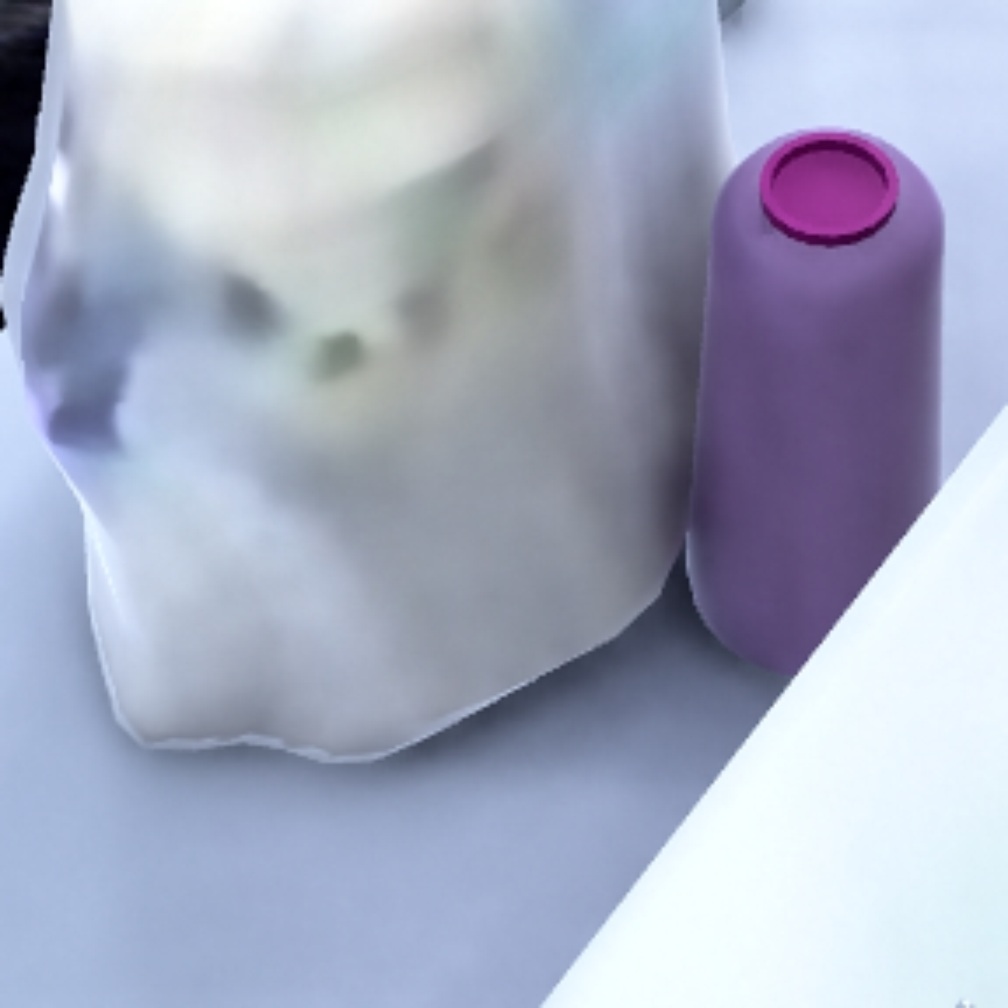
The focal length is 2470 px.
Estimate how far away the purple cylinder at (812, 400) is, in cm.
50.0
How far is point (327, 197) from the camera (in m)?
0.432
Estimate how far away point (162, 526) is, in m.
0.493
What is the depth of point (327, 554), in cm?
48.8
